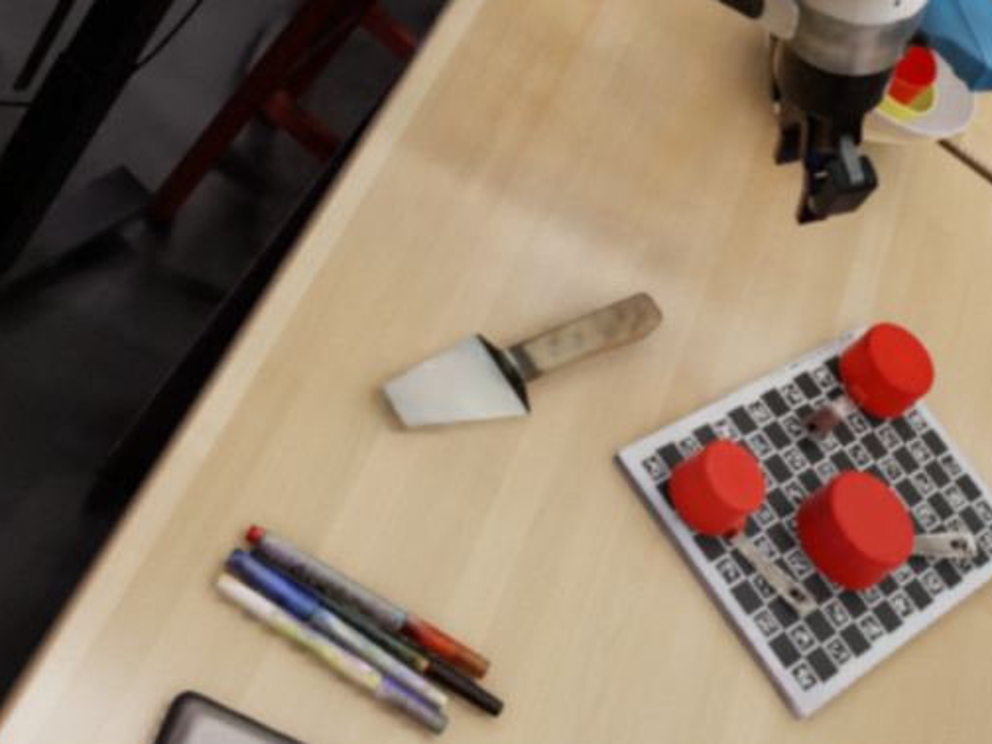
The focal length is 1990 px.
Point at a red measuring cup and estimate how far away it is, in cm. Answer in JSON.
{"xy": [843, 548], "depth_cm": 126.8}
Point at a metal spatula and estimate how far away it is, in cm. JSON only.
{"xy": [467, 380], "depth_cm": 121.2}
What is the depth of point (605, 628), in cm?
117.0
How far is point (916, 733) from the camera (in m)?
1.264
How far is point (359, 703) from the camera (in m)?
1.046
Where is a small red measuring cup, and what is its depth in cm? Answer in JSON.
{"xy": [717, 479], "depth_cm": 122.5}
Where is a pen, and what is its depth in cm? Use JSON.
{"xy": [428, 713], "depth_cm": 105.2}
